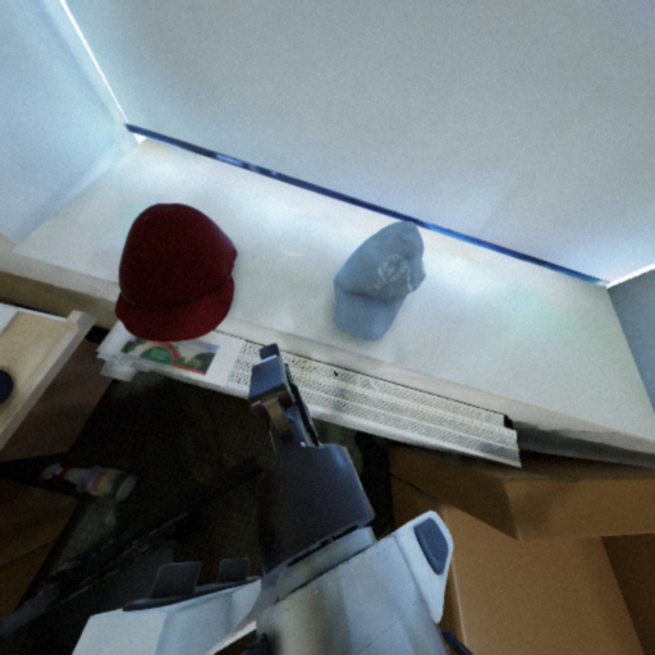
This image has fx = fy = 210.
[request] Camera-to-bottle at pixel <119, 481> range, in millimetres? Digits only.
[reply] 804
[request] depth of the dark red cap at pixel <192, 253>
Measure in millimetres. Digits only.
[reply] 344
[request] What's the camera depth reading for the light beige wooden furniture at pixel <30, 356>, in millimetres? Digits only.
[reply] 388
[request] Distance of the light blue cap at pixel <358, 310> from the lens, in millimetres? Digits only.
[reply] 388
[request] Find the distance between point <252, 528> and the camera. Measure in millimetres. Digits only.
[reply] 867
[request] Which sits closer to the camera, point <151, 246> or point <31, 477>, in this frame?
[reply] point <151, 246>
